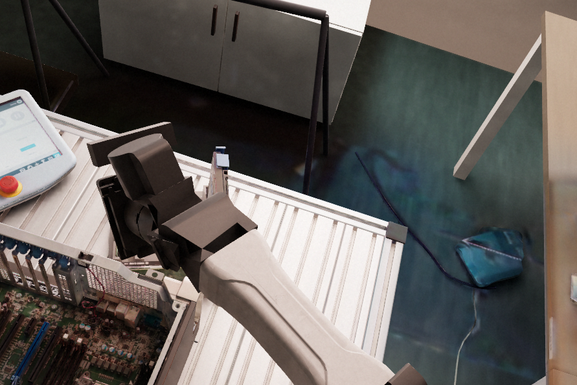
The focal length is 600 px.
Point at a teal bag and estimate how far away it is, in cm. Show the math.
Location: (498, 251)
Opposite edges: (481, 228), (507, 279)
Span in pixels = sqrt((507 - 481)^2 + (279 - 228)^2) = 57 px
True span ≈ 21.5 cm
Distance from the camera = focal length * true span / span in pixels = 600 * 21.5 / 57 = 226.3 cm
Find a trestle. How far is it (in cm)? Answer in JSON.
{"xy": [314, 12], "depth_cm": 174.1}
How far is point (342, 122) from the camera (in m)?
2.488
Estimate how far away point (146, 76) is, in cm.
242.8
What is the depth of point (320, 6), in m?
2.081
